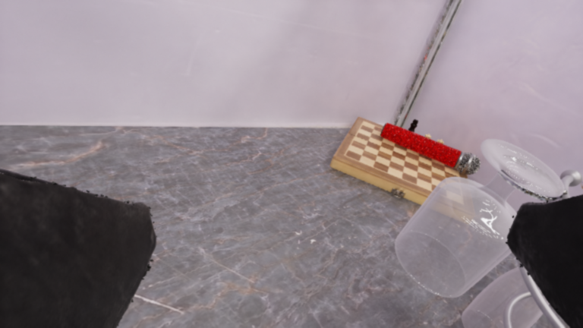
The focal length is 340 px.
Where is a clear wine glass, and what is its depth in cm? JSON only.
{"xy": [469, 217], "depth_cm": 23.4}
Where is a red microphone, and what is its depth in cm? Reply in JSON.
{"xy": [392, 133], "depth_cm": 82.0}
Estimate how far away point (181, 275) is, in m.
0.397
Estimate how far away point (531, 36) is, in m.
0.739
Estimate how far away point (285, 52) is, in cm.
74.2
